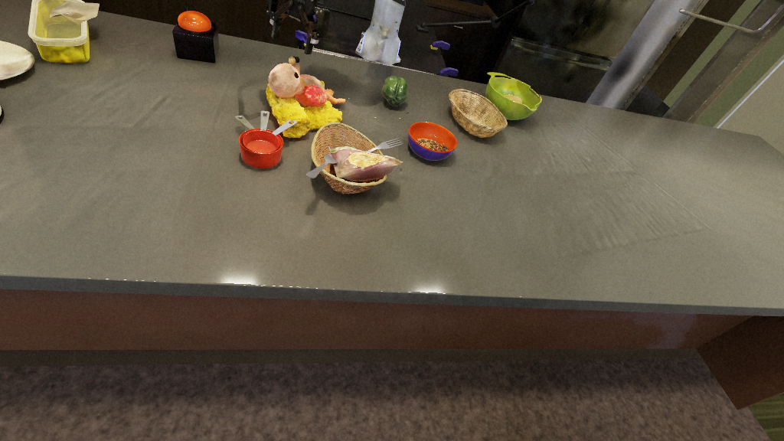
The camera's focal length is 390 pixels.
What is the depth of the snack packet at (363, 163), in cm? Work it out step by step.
True size ≈ 7.1 cm
Edges: (360, 181), (366, 151)
Apparent size = √((366 - 360)² + (181 - 151)²) = 31 px
Distance = focal length × true size / apparent size = 390 × 7.1 / 31 = 89.3 cm
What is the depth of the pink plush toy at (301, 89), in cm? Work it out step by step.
True size ≈ 15.3 cm
Edges: (275, 65), (320, 106)
Apparent size = √((320 - 275)² + (106 - 65)²) = 61 px
Distance = focal length × true size / apparent size = 390 × 15.3 / 61 = 97.8 cm
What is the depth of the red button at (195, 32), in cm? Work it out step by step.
True size ≈ 12.8 cm
Edges: (192, 60), (199, 12)
Apparent size = √((199 - 192)² + (60 - 12)²) = 49 px
Distance = focal length × true size / apparent size = 390 × 12.8 / 49 = 101.9 cm
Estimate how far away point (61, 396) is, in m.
1.242
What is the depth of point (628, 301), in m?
0.859
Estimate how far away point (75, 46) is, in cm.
92.8
